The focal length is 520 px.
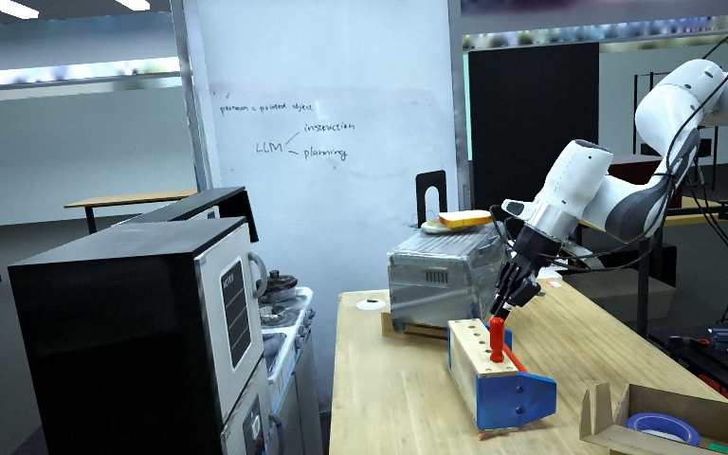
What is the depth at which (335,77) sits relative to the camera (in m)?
2.013

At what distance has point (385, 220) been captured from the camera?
7.078 ft

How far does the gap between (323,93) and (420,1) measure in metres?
0.525

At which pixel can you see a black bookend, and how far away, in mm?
[433,180], 1498 mm

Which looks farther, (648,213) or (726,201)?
(726,201)

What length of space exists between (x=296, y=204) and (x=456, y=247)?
96.2 centimetres

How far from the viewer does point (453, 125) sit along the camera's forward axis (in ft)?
7.044

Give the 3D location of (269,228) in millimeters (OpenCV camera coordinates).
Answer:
(-376, 6, 2064)

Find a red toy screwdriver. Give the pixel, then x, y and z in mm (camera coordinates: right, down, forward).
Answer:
[495,327], at (232, 177, 918)

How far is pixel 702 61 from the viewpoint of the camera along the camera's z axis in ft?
3.307

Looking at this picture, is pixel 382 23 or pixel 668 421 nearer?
pixel 668 421

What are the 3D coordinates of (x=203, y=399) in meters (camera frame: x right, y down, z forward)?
(-0.254, 0.272, 0.819)

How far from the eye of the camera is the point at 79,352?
803 millimetres

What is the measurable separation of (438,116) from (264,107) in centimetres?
69.9

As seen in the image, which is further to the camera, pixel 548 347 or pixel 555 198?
pixel 548 347

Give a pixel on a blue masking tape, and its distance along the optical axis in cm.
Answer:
[636,423], 86.5 cm

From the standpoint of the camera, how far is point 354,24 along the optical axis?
1.993 meters

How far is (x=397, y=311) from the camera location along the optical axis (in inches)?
50.34

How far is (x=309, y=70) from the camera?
198.9 cm

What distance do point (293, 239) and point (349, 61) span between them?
73.5 centimetres

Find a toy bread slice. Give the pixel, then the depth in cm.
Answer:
(450, 222), 136.6 cm
